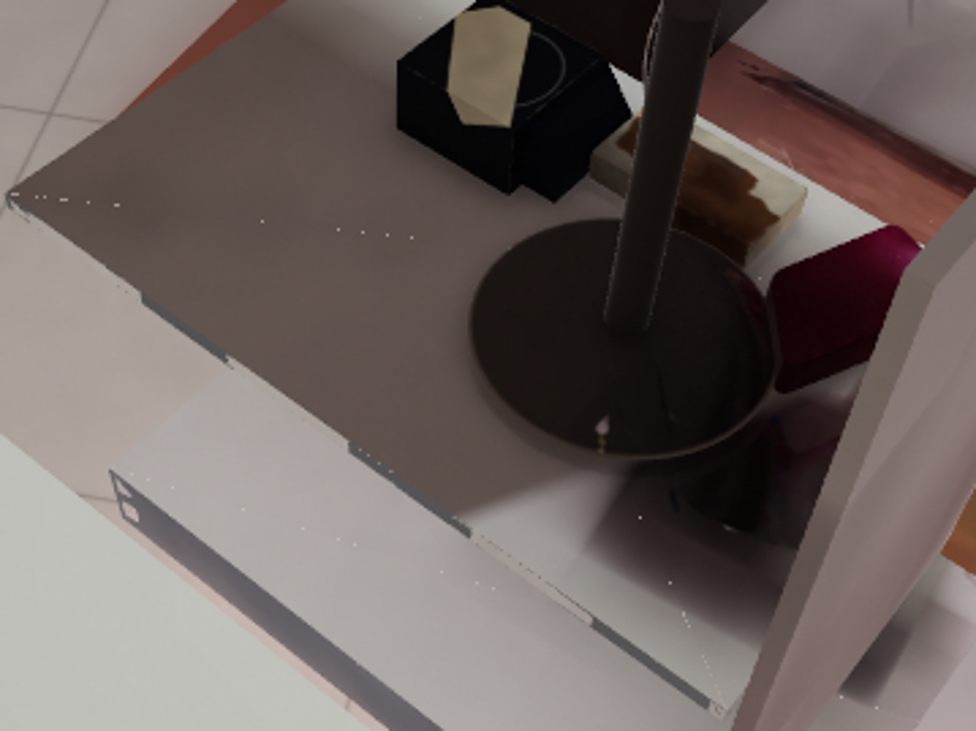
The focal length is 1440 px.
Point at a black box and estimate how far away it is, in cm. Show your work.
Position in the image: (490, 88)
Opposite edges: (420, 43), (594, 148)
Apparent span = √((594 - 420)² + (148 - 43)²) = 203 px
Real span ≈ 17.5 cm
Depth = focal length · real span / apparent span = 1440 · 17.5 / 203 = 124.1 cm
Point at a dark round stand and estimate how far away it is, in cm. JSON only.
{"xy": [656, 379], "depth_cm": 110.7}
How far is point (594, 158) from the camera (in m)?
1.24
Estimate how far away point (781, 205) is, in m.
1.21
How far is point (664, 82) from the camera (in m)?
0.92
